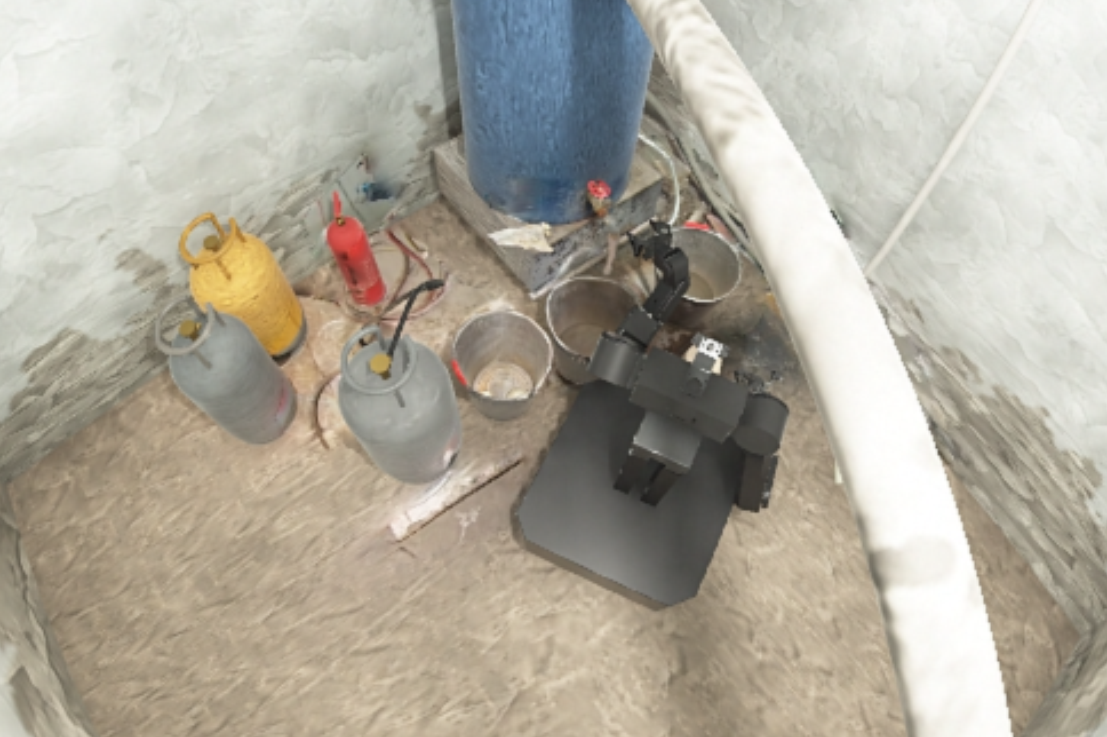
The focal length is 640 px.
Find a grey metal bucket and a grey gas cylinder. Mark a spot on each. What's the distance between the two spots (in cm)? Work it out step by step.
Grey metal bucket: at (513, 337), depth ≈ 225.4 cm
Grey gas cylinder: at (412, 392), depth ≈ 173.0 cm
Difference across the image ≈ 31.7 cm
Depth difference = 225.4 - 173.0 = 52.4 cm
Straight-line distance = √(difference across the image² + depth difference²) = √(31.7² + 52.4²) = 61.2 cm
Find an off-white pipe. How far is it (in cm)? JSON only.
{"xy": [950, 154], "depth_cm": 149.3}
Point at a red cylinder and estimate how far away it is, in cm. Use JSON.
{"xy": [369, 284], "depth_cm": 241.8}
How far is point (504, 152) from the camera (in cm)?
189.8
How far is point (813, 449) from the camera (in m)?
2.182
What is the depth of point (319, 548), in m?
2.065
